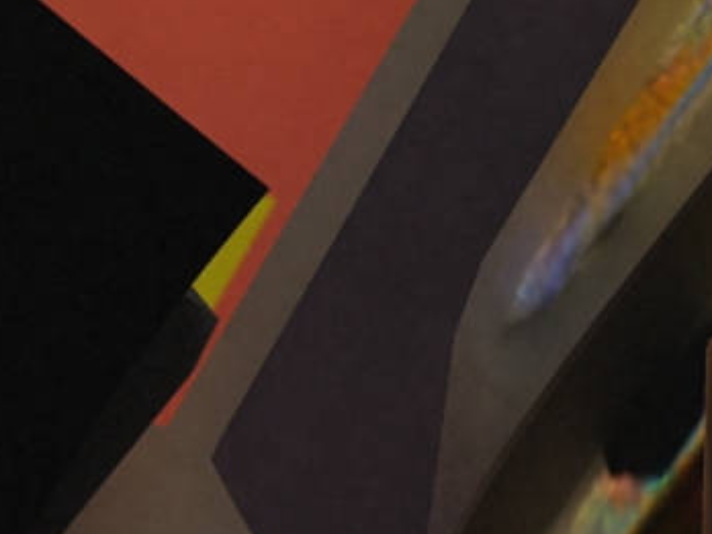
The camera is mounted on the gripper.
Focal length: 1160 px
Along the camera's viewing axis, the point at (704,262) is 15.9 cm out.
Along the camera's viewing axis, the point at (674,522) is 15.5 cm out.
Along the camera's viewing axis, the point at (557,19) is 20.4 cm out.
